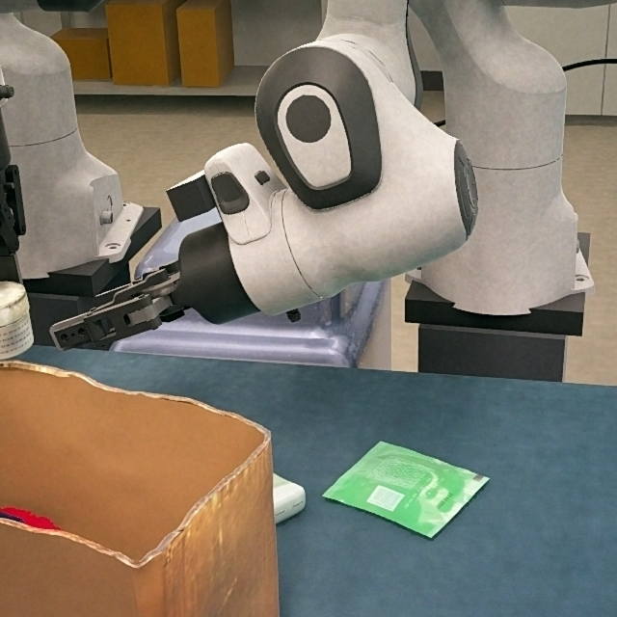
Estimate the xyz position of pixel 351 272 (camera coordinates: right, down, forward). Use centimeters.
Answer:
(3.1, -2.6, 83.7)

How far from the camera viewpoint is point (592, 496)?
2.832ft

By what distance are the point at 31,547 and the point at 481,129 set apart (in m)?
0.615

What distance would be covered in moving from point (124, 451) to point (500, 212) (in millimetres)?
489

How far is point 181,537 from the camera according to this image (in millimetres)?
588

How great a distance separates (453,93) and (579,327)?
0.250 m

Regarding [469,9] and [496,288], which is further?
[496,288]

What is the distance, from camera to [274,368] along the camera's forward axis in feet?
3.475

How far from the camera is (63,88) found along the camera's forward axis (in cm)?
118.1

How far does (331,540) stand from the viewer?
2.707ft

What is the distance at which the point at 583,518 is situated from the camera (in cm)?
83.9

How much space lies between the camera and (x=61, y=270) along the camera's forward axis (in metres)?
1.222

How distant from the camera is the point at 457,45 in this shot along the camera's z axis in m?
1.027

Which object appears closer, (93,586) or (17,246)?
(93,586)

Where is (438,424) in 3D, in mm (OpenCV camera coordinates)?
(107, 96, 962)

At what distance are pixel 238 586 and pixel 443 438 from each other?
1.057ft

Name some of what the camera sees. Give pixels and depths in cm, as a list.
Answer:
- green packet (415,506): 84.6 cm
- white container (11,340): 93.6 cm

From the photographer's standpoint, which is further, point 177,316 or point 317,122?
point 177,316
